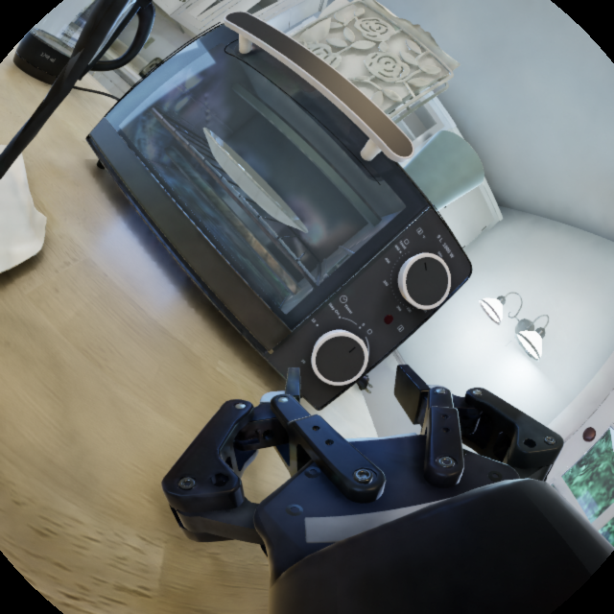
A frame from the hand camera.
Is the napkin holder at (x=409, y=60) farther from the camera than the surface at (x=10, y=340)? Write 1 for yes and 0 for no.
1
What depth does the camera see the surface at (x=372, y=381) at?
About 70in.
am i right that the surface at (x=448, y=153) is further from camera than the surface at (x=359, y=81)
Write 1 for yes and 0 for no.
1
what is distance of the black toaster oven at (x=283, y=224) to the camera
About 8in.
